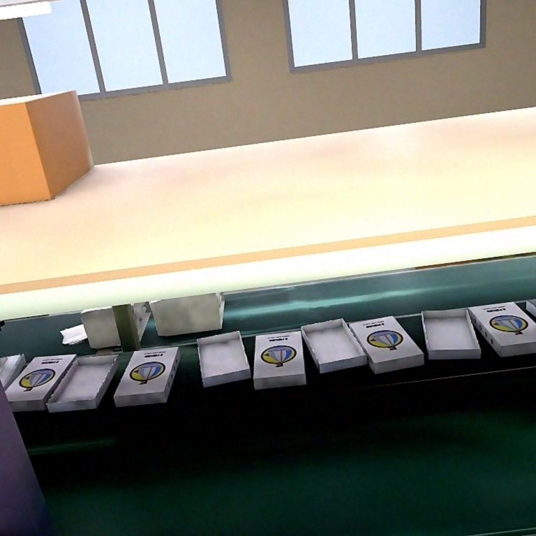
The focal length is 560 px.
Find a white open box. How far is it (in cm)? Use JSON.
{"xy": [449, 338], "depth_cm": 128.8}
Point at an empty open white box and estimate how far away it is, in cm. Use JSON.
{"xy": [76, 384], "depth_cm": 130.5}
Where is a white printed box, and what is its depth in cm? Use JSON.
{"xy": [157, 378], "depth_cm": 123.7}
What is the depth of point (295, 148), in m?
1.166
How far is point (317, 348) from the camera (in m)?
1.321
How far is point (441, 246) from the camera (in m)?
0.606
